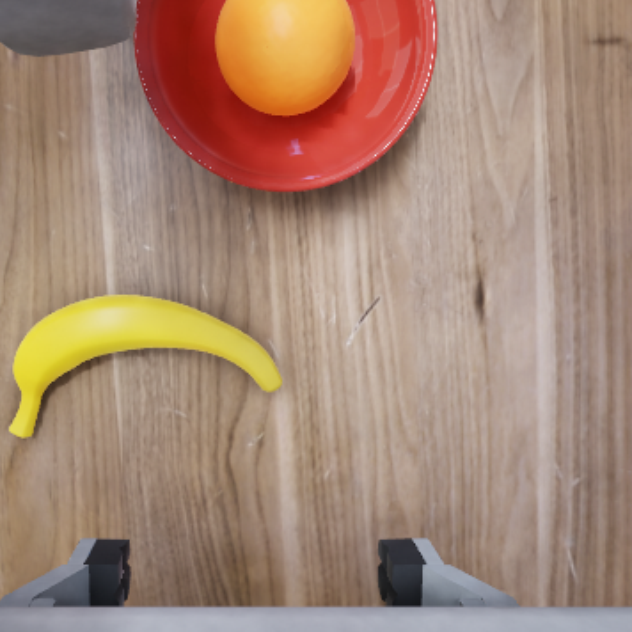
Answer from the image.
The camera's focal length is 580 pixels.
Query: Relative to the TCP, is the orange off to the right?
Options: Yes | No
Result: Yes
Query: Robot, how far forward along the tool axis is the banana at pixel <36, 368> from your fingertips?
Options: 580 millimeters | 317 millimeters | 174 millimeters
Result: 174 millimeters
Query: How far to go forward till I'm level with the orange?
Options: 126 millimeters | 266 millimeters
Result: 126 millimeters
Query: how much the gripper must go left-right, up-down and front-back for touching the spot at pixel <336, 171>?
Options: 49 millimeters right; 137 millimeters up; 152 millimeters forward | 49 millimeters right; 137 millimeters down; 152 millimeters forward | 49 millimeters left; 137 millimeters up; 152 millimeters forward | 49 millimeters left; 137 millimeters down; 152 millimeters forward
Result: 49 millimeters right; 137 millimeters up; 152 millimeters forward
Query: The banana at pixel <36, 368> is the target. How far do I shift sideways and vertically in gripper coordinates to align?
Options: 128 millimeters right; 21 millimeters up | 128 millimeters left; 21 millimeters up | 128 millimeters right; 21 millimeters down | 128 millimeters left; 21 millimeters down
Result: 128 millimeters left; 21 millimeters up
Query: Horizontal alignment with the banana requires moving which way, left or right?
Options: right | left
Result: left
